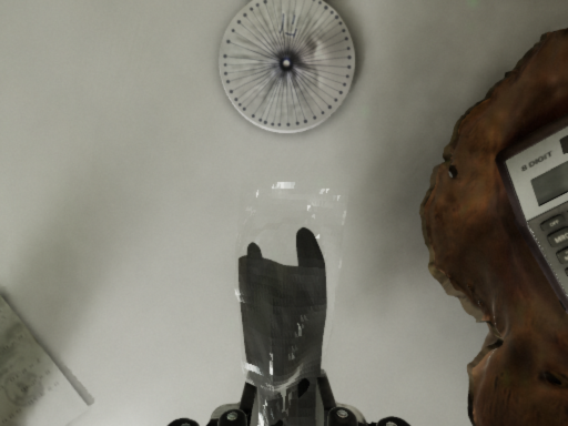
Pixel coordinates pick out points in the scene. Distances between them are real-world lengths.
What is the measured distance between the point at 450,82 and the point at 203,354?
0.299 meters

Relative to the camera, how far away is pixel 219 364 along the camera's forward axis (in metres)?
0.218

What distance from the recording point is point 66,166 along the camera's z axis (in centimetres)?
20.9

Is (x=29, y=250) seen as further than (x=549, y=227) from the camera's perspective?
Yes

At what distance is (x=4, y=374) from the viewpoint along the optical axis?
21.9 cm

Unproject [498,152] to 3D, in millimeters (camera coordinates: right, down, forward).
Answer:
(140, -39, 168)

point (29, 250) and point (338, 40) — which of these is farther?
point (29, 250)

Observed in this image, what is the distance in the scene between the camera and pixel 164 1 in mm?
200

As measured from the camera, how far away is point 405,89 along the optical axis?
20.3 centimetres

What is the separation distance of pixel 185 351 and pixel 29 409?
0.144 metres

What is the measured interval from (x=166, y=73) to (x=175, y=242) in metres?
0.135

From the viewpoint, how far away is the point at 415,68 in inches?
7.94

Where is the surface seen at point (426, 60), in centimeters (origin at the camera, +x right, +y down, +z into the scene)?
(11.1, -11.9, 20.1)

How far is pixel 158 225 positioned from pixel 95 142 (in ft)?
0.272

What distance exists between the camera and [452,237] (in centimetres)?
17.1

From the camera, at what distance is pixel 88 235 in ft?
0.697
